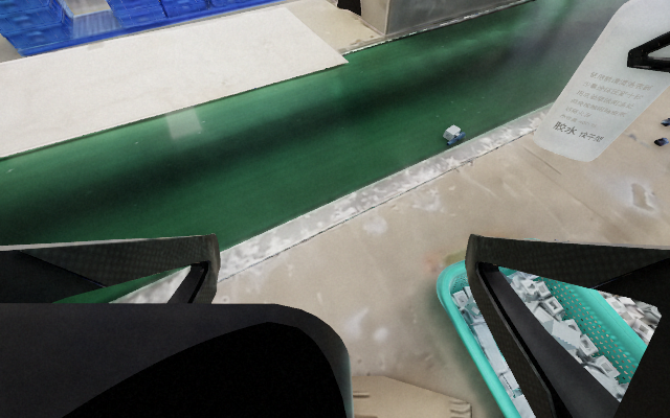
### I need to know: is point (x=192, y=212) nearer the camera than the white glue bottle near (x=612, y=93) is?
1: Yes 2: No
2

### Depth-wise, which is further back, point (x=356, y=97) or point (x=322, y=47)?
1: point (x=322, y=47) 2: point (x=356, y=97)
1

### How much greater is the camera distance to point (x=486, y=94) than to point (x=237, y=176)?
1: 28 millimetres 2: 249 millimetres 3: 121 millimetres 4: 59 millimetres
3

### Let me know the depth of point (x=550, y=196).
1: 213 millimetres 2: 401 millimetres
2

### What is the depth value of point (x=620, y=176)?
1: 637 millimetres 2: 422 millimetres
2

